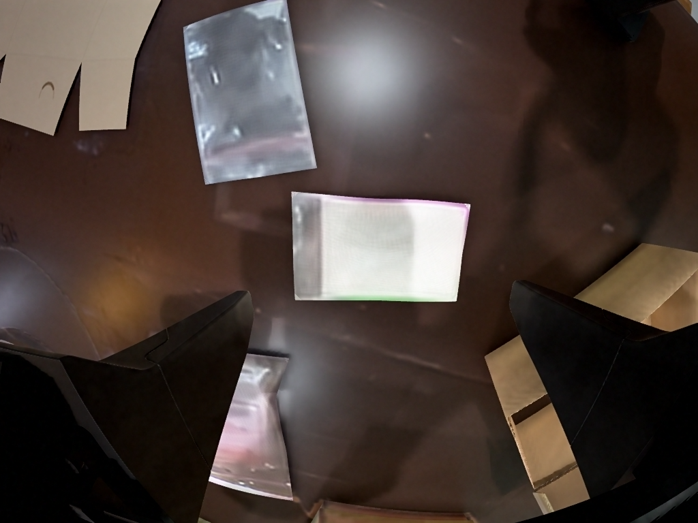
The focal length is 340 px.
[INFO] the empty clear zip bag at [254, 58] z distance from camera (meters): 0.120
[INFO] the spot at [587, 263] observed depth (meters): 0.149
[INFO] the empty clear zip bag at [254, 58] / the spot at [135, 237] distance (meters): 0.100
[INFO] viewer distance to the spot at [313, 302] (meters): 0.154
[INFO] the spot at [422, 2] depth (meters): 0.114
